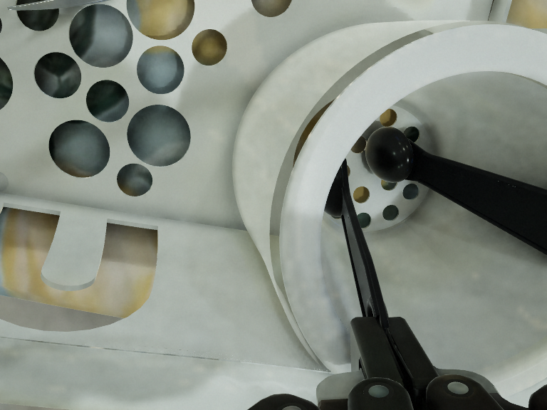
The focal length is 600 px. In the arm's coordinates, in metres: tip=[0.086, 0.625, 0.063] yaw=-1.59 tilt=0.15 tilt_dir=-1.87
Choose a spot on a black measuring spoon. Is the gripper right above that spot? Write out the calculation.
Black measuring spoon: pixel (525, 222)
Going straight down, the gripper lands at: (338, 293)
Error right in the picture ≈ 0.068 m
Error up in the picture ≈ 0.020 m
Picture right, in the arm's axes = (cos(yaw), sin(yaw)) = (cos(-1.59), sin(-1.59)) = (-0.019, -1.000)
Picture up, in the arm's axes = (-sin(yaw), cos(yaw)) = (1.000, -0.019)
Move = error right × picture right + error up × picture up = 0.068 × (-0.019, -1.000) + 0.020 × (1.000, -0.019) = (0.019, -0.068) m
Goal = tip + move = (0.086, 0.625) + (0.019, -0.068) = (0.105, 0.557) m
Distance to move = √(0.019² + (-0.068)²) = 0.071 m
Lined up (within 0.02 m)? 0.071 ≥ 0.02, so no
